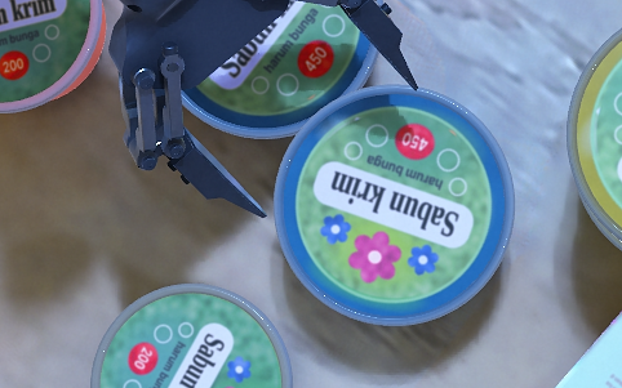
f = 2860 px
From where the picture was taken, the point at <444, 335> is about 1.40 meters away.
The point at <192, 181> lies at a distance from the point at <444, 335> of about 0.19 meters.
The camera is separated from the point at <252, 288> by 1.42 meters.
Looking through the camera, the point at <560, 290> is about 1.39 meters away.
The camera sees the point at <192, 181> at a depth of 1.28 meters.
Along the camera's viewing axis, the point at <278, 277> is 1.42 meters out.
